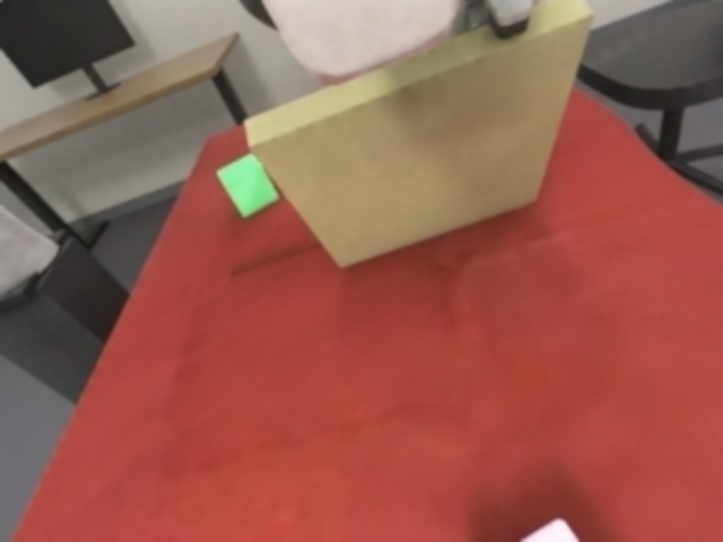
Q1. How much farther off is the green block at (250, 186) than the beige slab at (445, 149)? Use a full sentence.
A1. The green block at (250, 186) sits deeper in the scene than the beige slab at (445, 149), by 28.4 cm.

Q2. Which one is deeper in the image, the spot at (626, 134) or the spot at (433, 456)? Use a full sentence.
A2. Between the spot at (433, 456) and the spot at (626, 134), the object deeper in the scene is the spot at (626, 134).

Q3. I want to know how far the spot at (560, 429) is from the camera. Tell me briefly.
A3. The camera depth at the spot at (560, 429) is 25.3 cm.

